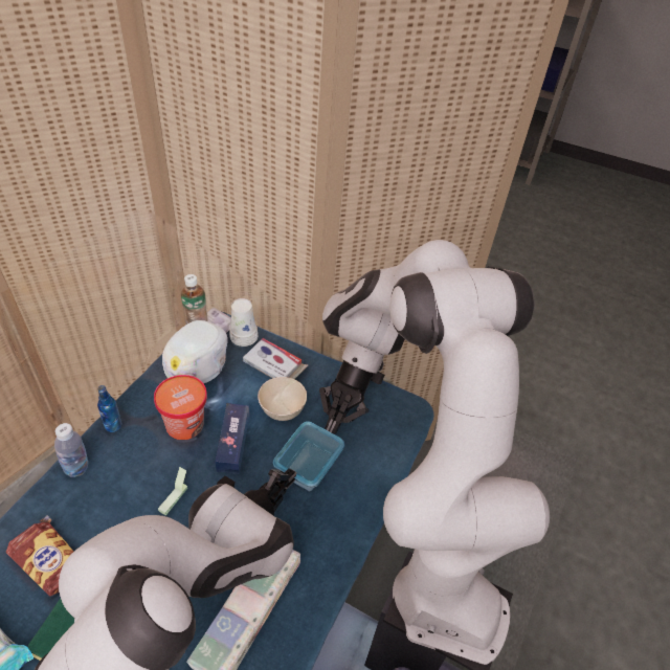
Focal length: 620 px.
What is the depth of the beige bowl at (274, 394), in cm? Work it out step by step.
Actual size ~ 11.6 cm
Edges: (258, 398), (306, 398)
Size in pixels = 306 - 258 = 48 px
Distance from the camera = focal length * actual size / size in pixels = 620 * 11.6 / 48 = 149.8 cm
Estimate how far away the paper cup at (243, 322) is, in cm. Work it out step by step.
Actual size ~ 10.7 cm
Edges: (243, 298), (243, 338)
Size in pixels = 338 - 298 = 40 px
Distance from the camera = focal length * actual size / size in pixels = 620 * 10.7 / 40 = 165.8 cm
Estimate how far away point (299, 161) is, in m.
1.437
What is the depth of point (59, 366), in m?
2.030
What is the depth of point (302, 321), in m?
1.793
